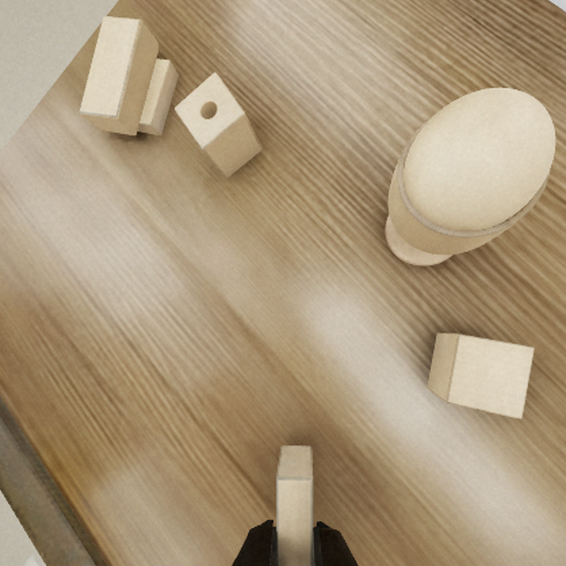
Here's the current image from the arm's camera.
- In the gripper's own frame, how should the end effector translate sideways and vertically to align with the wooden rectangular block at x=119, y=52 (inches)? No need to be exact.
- left 4 in / up 10 in
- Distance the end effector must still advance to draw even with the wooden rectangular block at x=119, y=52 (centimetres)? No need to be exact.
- 4 cm
